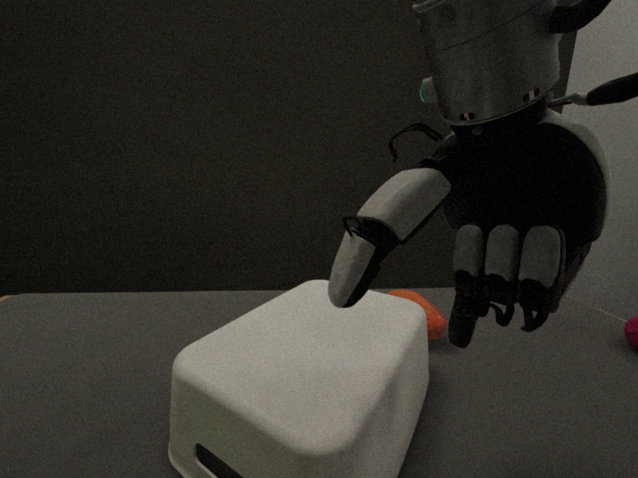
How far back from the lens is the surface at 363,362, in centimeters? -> 26.0
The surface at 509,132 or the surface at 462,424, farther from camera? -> surface at 462,424
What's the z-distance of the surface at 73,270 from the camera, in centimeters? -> 78.6
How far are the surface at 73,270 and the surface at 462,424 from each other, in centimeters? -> 96.0
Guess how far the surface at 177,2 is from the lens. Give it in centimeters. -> 67.5
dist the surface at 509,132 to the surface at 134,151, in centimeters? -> 82.8
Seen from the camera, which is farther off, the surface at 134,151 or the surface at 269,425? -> surface at 134,151
